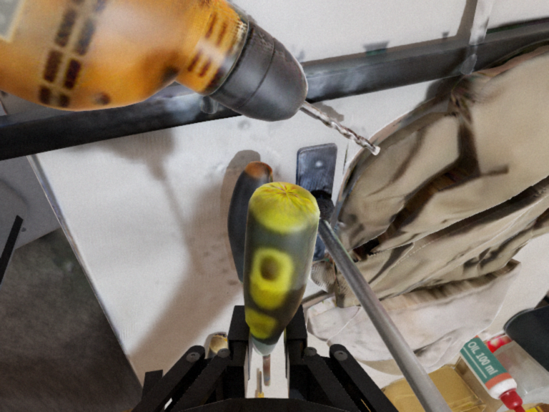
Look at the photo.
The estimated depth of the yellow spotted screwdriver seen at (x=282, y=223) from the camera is 9.4 centimeters.
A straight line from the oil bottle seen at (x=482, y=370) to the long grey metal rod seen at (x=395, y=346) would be 39.3 centimeters long.
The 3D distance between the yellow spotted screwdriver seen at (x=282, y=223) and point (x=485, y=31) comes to 23.0 centimeters.
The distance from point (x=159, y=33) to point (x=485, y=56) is 21.6 centimeters.
